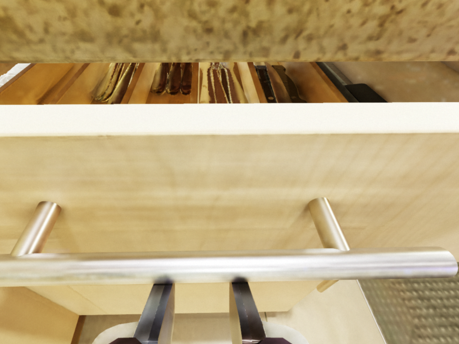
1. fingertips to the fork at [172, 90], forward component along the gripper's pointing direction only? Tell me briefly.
The fork at [172, 90]: 17.1 centimeters.
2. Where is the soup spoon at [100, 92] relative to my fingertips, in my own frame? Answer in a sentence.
I'd say 11.5 centimeters left, 13.7 centimeters up and 16.1 centimeters forward.
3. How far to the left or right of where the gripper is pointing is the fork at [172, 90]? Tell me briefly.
Something like 3.5 centimeters left.
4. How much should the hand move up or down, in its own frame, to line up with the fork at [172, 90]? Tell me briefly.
14.3 centimeters up in the tool frame.
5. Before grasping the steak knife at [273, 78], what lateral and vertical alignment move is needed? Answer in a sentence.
Move 8.9 centimeters right and 16.4 centimeters up.
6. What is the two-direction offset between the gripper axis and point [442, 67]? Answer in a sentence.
Adjust 21.7 centimeters right and 14.5 centimeters up.
